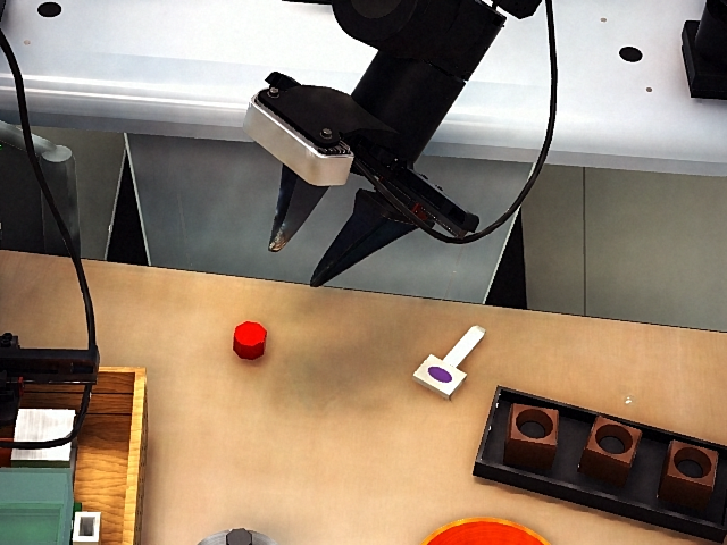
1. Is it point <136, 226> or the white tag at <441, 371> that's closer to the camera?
white tag at <441, 371>
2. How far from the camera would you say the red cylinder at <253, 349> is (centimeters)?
101.9
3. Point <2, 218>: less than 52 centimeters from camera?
No.
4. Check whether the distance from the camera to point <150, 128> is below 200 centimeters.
Yes.
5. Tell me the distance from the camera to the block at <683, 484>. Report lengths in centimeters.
95.5
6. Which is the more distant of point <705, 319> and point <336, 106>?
point <705, 319>
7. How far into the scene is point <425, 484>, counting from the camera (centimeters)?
97.1
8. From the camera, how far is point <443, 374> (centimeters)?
102.5
